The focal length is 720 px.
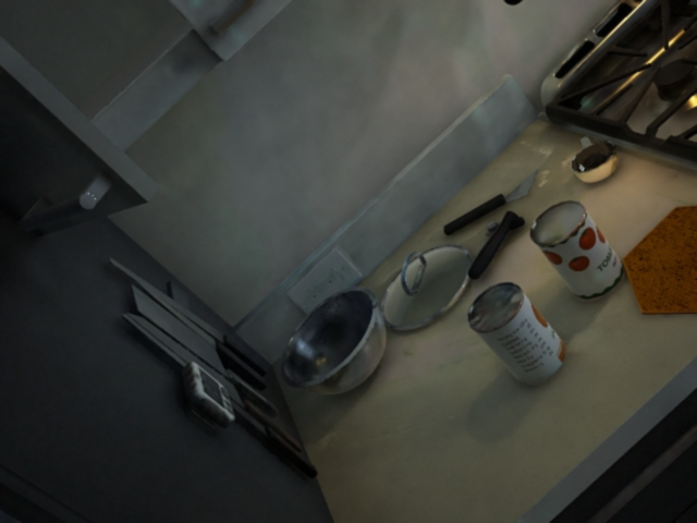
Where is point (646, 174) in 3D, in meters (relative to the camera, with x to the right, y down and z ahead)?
(0.422, -0.123, 1.024)

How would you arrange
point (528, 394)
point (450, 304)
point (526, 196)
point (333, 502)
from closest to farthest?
point (528, 394), point (333, 502), point (450, 304), point (526, 196)

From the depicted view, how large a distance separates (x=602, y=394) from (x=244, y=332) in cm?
68.5

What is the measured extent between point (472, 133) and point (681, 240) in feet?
1.634

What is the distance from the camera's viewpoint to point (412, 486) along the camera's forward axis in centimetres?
90.8

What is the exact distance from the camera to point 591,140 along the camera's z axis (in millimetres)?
1170

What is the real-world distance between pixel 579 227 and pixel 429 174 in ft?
1.554

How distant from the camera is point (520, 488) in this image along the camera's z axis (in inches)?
31.54

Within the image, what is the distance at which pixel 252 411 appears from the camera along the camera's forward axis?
96.4 centimetres

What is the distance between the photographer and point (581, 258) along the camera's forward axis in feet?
2.898

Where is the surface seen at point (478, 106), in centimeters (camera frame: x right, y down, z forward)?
(23.2, -27.7, 128.7)

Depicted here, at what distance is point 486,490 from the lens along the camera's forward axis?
829mm

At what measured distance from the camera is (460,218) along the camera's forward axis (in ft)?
4.065

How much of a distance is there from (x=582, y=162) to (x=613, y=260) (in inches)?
10.56

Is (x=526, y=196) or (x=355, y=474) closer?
(x=355, y=474)

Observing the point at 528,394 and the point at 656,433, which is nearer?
the point at 656,433

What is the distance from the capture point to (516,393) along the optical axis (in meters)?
0.900
